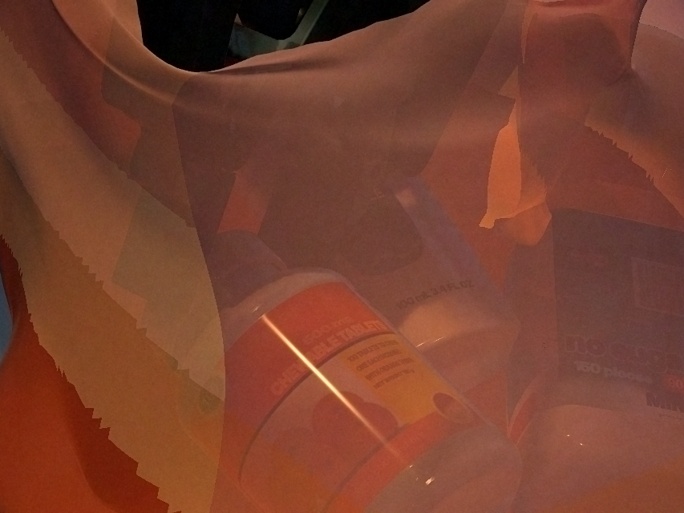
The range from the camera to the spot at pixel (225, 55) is 55.3 cm.
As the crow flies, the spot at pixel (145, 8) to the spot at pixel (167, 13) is 0.7 cm.
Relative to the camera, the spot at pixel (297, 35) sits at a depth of 57.2 cm.
